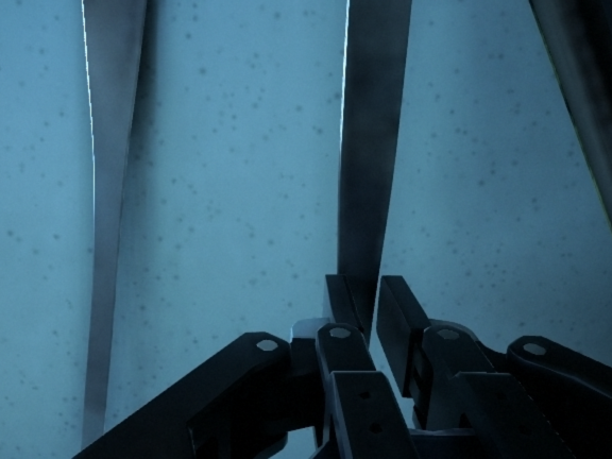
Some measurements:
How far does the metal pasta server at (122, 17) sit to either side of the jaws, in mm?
For the metal pasta server at (122, 17): 84 mm to the left.

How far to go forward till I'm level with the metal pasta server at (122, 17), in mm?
That'd be 48 mm.

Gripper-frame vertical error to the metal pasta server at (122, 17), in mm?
Roughly 92 mm up.

